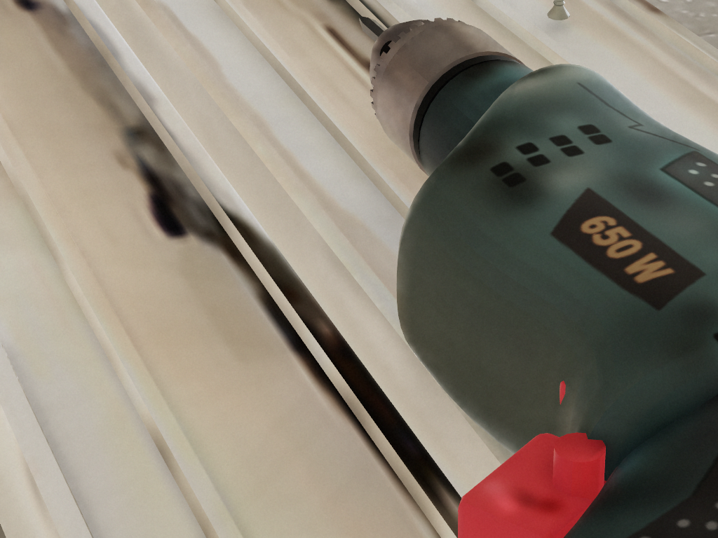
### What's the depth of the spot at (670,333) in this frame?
Approximately 43.4 centimeters.

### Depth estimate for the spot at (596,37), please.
It's about 72.5 centimeters away.

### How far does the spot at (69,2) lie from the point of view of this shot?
Depth: 74.6 centimeters.

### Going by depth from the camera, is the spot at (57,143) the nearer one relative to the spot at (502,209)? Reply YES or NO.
NO

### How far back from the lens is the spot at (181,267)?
Maybe 59.0 centimeters.

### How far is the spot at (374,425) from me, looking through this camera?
About 51.7 centimeters.

